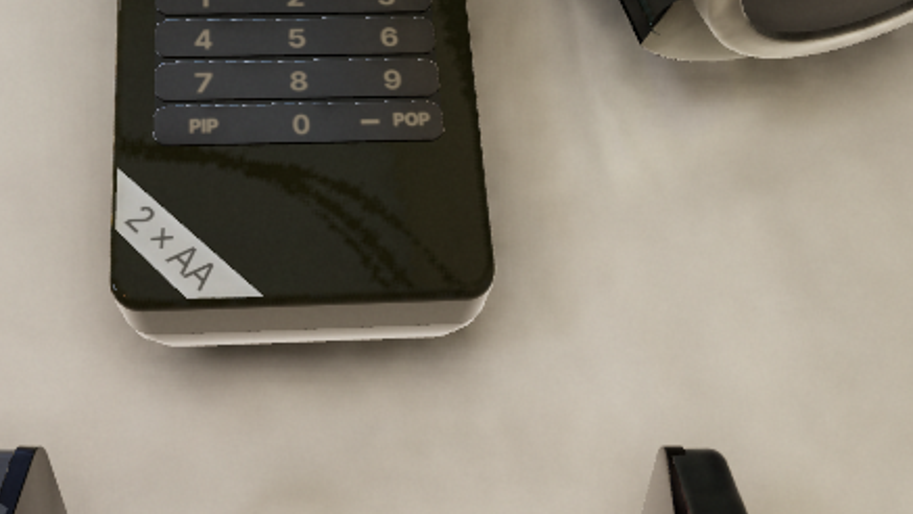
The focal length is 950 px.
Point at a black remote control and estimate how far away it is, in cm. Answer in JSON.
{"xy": [331, 195], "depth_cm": 13.6}
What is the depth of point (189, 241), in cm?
13.2
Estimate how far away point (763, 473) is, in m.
0.154
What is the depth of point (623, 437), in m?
0.155
